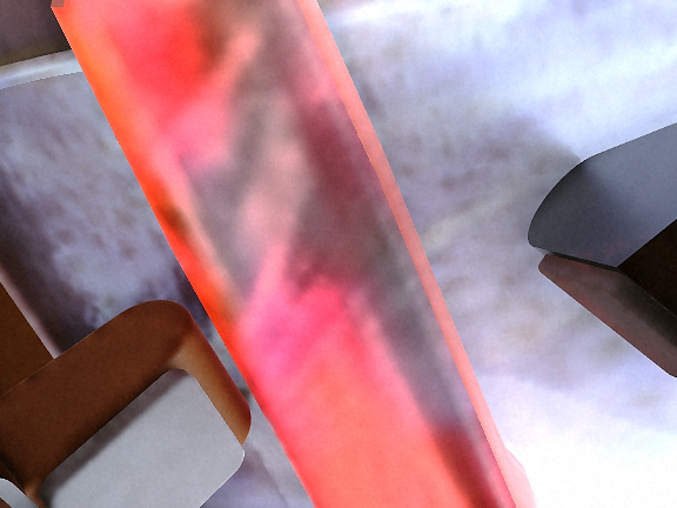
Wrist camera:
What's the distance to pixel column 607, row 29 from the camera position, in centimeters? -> Close to 9.5 cm.
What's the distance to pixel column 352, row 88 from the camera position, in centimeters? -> Close to 9.5 cm.
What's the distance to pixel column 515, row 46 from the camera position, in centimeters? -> Close to 9.7 cm.
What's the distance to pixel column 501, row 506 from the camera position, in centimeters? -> Close to 12.8 cm.
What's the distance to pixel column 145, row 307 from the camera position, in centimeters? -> Close to 11.7 cm.
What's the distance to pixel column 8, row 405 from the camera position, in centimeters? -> Close to 11.1 cm.
